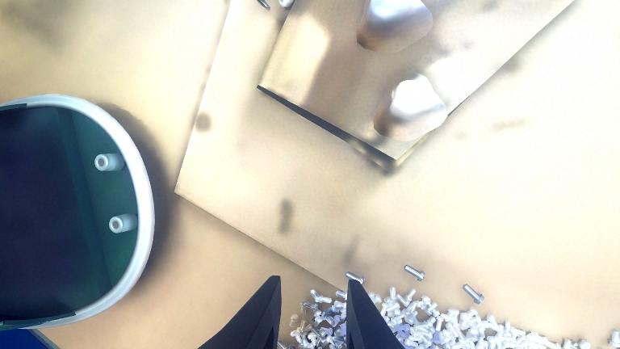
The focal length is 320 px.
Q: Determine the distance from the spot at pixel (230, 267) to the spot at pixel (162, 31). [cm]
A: The actual distance between the spot at pixel (230, 267) and the spot at pixel (162, 31) is close to 15.6 centimetres.
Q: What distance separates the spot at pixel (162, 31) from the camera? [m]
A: The depth of the spot at pixel (162, 31) is 0.207 metres.
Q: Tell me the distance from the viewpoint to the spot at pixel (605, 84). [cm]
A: The estimated depth of the spot at pixel (605, 84) from the camera is 14.8 centimetres.
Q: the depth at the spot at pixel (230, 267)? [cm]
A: Looking through the camera, the spot at pixel (230, 267) is about 20.5 centimetres away.
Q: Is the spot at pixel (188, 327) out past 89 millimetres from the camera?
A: Yep.
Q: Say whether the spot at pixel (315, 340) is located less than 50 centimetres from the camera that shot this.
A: Yep.
